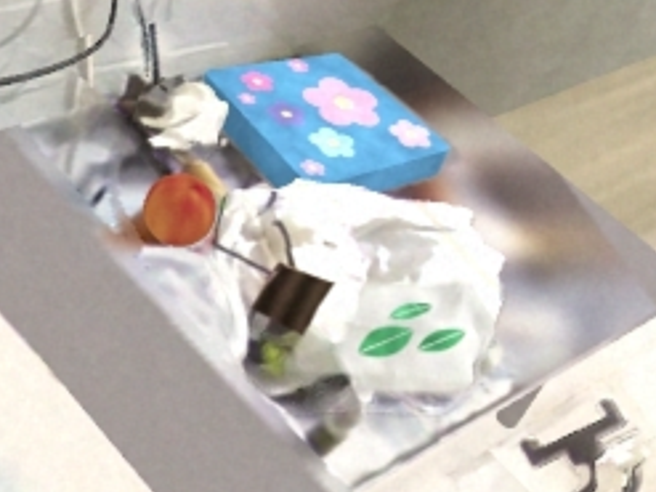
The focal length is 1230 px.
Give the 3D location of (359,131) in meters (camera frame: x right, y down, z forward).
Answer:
(0.031, -0.117, 1.296)

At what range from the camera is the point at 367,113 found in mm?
1327

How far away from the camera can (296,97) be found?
130.7 centimetres

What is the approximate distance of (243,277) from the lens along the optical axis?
3.434 feet

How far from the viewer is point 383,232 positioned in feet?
3.700

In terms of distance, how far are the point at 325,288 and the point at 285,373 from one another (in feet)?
0.291

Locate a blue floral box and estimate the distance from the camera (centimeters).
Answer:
[282, 126], 125.9 centimeters

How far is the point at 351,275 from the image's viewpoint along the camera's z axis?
1.065m

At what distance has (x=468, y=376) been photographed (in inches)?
41.32

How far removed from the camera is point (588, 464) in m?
1.083

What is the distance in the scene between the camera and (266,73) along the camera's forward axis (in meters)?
1.323

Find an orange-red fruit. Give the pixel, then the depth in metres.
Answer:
[184, 208], 1.082 metres

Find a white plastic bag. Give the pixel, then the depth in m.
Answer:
(341, 261), 1.070 m

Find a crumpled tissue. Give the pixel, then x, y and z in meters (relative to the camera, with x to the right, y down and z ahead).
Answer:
[176, 139], at (-0.146, -0.101, 1.187)

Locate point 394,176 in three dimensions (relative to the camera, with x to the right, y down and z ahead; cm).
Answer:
(6.6, -7.0, 128.8)
